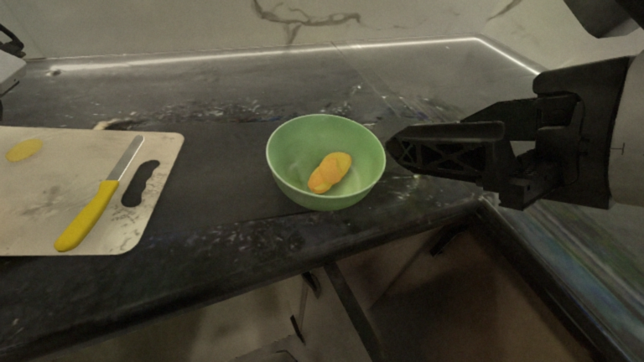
Estimate the camera's range to the yellow handled knife located at [64, 244]. Give it in centimetres. Answer in JSON.
Answer: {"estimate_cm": 26.9}
Between the potato slice located at [18, 149] and the cutting board located at [64, 188], how far is it? Give it in centimetres. Answer in JSON.
Answer: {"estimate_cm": 10.8}
Out of the green bowl located at [308, 131] and the surface at [602, 75], which one is the farther away? Answer in JSON.
Answer: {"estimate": "green bowl located at [308, 131]"}
Tell me how far into the scene the potato slice located at [18, 149] sits, measured from the camera. Give it in centimetres. Answer in JSON.
Answer: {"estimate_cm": 35.3}
In the actual world, the green bowl located at [308, 131] is how far from the yellow handled knife located at [64, 244]? Give it in centimetres. Answer in JSON.
Answer: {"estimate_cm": 30.5}
